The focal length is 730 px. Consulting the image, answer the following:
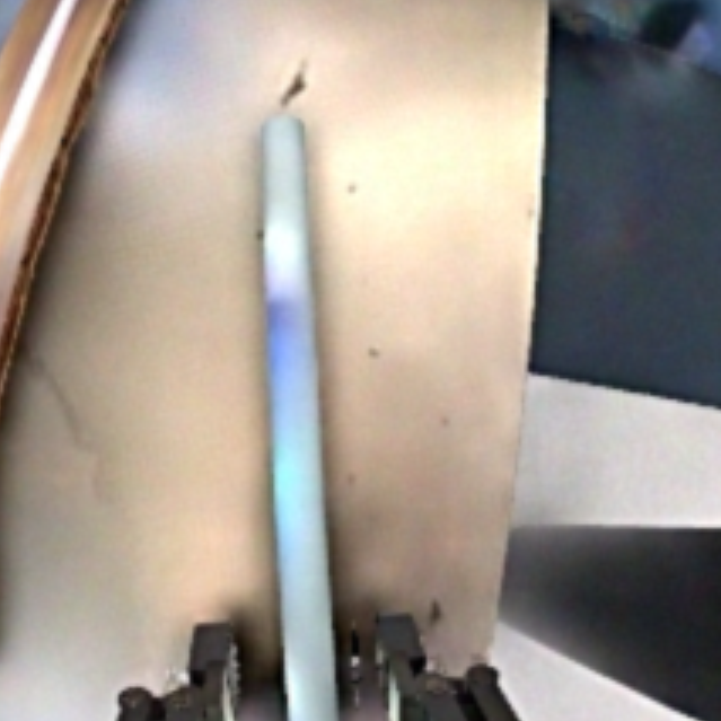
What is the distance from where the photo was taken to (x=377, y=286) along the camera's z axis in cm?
21.2

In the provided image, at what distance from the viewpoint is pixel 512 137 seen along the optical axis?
227 mm

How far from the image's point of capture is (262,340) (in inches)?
8.10

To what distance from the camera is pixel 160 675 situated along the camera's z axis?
0.604 ft

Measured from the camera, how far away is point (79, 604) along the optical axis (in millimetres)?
186

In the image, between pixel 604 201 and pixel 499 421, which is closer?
pixel 499 421

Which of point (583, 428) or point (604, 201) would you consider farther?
point (604, 201)

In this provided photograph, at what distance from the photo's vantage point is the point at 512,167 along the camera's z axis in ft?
0.737

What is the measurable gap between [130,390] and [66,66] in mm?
104

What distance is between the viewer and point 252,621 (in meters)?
0.190

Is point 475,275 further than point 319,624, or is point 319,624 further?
point 475,275

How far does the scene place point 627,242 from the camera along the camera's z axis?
3.855 ft

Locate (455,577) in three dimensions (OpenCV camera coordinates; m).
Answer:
(0.027, 0.060, 0.197)

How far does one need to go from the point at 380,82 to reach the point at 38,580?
0.605 feet

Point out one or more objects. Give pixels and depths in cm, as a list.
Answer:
- long thin rod (289, 174): 20.3 cm

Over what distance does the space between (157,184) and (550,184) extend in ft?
3.507

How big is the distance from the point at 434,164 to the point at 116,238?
0.100 meters

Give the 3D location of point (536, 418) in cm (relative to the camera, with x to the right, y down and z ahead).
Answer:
(20.5, 6.7, 83.7)
